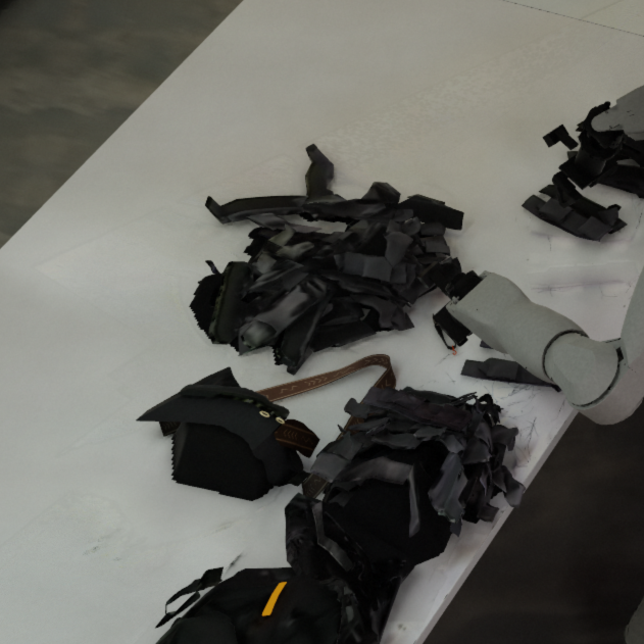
<question>Give the depth of the black bag at (239,446) relative to the camera. I need it in centimetres. Return JSON.</question>
<answer>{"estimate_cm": 418}</answer>
<question>Is the dark fabric scraps at (353,285) less than 200 cm out from the lens? Return JSON.</question>
<answer>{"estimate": false}</answer>
<question>What depth would a depth sensor at the camera report for the point at (320,144)? I need it in centimetres. Return JSON.</question>
<answer>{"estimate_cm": 496}</answer>
